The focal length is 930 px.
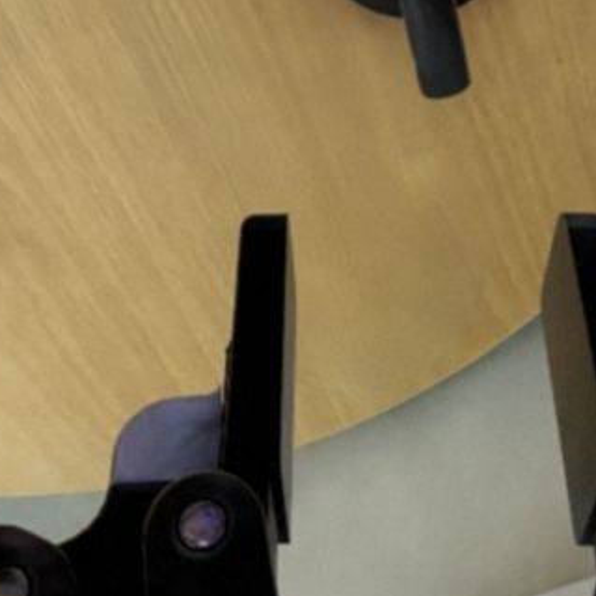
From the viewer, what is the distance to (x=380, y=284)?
0.454 m

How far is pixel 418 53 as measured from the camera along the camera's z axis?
0.934ft

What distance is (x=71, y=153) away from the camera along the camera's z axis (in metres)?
0.403

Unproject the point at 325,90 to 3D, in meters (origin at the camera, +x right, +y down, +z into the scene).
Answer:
(0.011, -0.085, 0.373)

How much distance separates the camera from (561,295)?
0.125m

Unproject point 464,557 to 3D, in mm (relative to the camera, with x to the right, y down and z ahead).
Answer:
(81, 121, 466)

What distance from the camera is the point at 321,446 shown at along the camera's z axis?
57.9 centimetres

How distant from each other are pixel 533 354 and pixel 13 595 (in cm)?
43.9

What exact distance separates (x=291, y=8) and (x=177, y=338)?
0.201 m

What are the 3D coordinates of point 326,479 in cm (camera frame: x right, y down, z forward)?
(1.8, 10.1, 56.0)

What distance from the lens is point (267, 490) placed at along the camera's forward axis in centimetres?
10.5

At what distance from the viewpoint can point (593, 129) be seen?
15.00 inches

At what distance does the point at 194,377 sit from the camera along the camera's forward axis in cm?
51.1

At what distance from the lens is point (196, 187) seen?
41.4 centimetres
